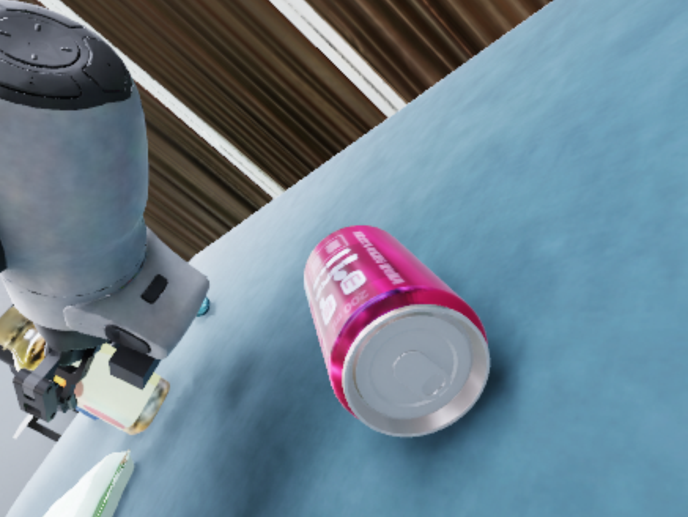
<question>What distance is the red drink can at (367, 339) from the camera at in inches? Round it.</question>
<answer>5 inches</answer>
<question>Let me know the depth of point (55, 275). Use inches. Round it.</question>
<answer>9 inches</answer>
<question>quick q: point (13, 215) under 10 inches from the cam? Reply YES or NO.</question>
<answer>YES</answer>
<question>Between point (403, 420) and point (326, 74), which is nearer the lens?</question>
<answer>point (403, 420)</answer>
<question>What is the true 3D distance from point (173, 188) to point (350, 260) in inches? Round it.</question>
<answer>52 inches</answer>
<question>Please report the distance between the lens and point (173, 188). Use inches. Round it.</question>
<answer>53 inches</answer>
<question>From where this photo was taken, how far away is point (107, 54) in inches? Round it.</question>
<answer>7 inches</answer>
